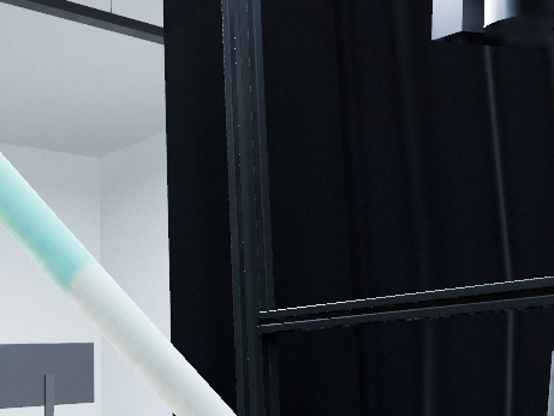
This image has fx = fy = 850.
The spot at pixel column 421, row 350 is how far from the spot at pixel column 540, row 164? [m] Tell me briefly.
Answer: Roughly 0.48 m.
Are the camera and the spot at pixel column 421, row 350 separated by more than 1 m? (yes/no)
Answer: Yes.
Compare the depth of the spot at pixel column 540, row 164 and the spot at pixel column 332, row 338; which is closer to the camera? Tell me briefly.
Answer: the spot at pixel column 540, row 164
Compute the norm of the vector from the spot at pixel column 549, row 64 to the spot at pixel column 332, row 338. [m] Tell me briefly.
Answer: Approximately 0.77 m.
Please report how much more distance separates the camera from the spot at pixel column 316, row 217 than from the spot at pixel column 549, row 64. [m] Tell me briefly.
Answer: Around 0.33 m, I think.
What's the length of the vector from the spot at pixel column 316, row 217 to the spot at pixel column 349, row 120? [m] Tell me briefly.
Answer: Approximately 0.26 m.
